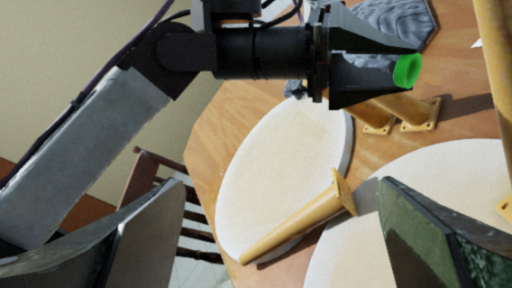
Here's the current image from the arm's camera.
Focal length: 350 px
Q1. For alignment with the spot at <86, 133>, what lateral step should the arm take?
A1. 17.1 centimetres left.

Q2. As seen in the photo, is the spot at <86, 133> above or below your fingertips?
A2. Above.

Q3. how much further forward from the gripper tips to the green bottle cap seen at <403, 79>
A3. 16.0 centimetres.

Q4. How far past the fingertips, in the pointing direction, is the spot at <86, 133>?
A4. 12.8 centimetres.

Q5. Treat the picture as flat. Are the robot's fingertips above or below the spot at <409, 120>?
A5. Below.

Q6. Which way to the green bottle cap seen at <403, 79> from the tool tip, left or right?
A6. Right.

